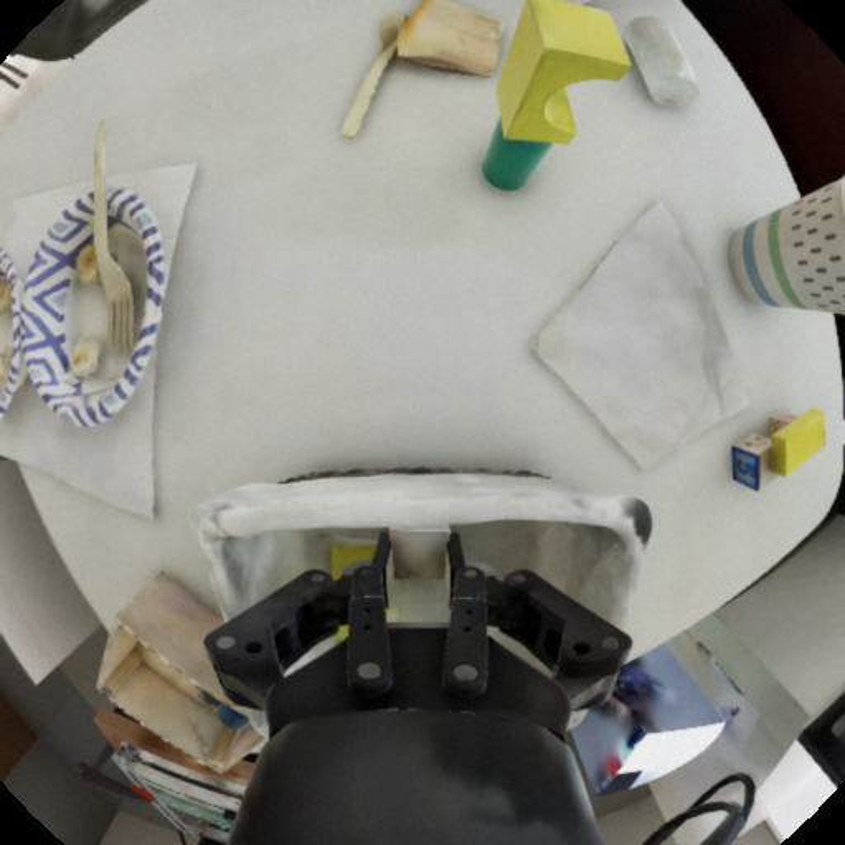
1. Ignoring left-right and up-down, how far ahead of the fingers along the gripper's pointing direction is the fork @ [119, 283] in centimetres? Number only.
1.7
2. How does the arm need to move the fingertips, in the gripper frame, to reach the white napkin @ [631, 322] in centimetres? Number only. Count right and down and forward as positive.
[12.6, -11.9, 3.4]
3. How far should the end effector advance along its axis to be level with the patterned paper bowl @ [50, 312] in centimetres? Number only.
1.0
4. Does the fork @ [119, 283] lie on the left-hand or right-hand side of the gripper?
left
5. Which way is the patterned paper bowl @ [50, 312] from the fingertips, left or right, and how far in centimetres? Number only. Positive means right.
-26.4
6. How far up or down in the gripper frame must the TCP shift to be aligned with the patterned paper bowl @ [50, 312] in centimetres? Number only. Count down as positive.
-14.2
